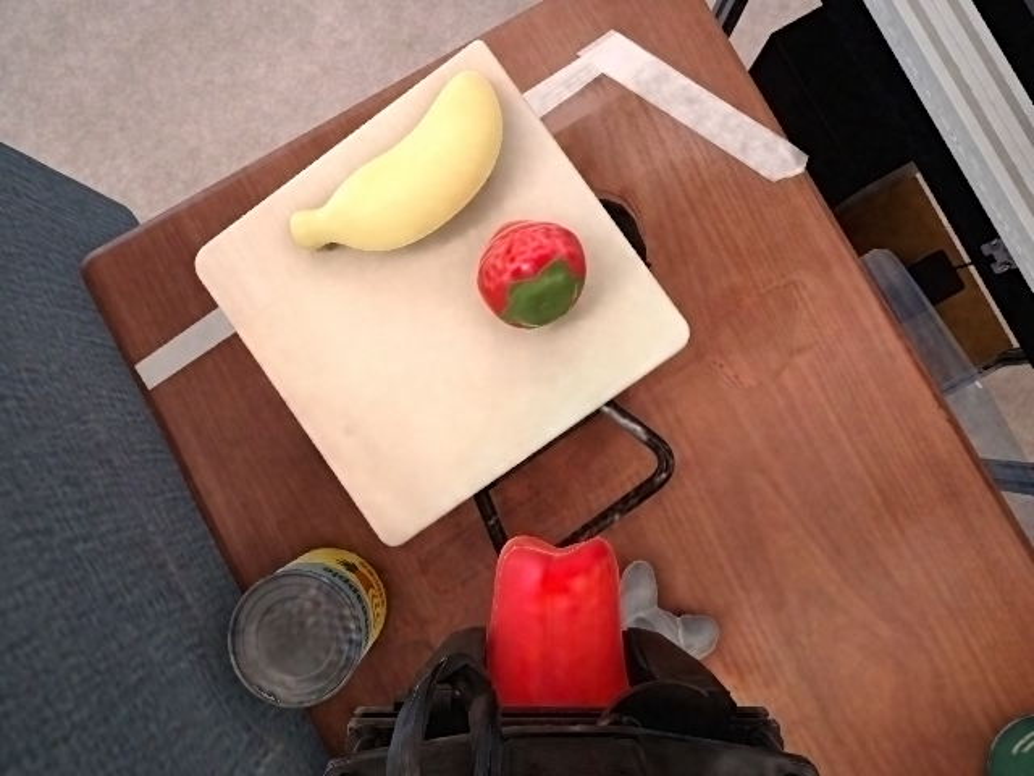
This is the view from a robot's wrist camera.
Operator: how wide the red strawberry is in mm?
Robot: 38mm
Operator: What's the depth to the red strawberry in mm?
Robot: 212mm
